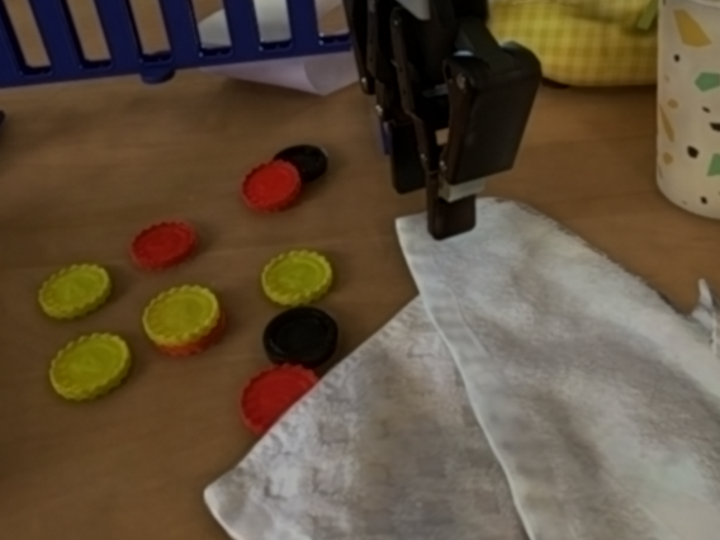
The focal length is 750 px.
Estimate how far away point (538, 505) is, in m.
0.240
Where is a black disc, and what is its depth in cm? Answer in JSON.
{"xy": [294, 332], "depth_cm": 31.4}
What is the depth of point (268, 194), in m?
0.394
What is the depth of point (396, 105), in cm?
34.6
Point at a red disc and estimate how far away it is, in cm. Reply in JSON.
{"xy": [152, 246], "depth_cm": 37.0}
